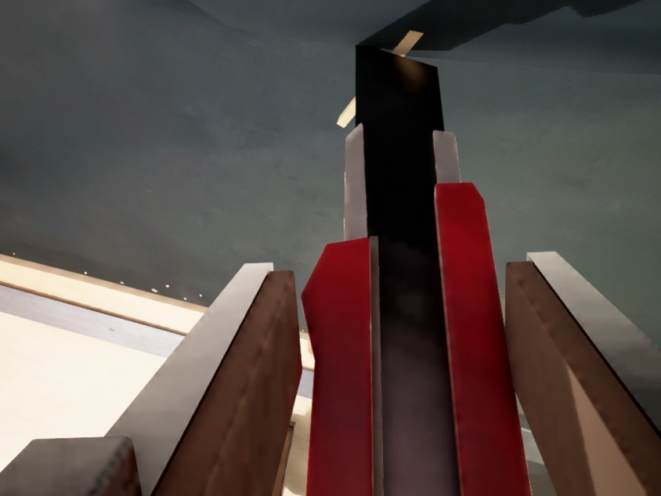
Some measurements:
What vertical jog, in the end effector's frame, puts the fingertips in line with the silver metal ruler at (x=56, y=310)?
7.3 centimeters down.

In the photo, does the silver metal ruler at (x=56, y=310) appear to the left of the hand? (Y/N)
Y.

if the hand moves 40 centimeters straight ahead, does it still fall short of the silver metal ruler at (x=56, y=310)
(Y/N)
N.

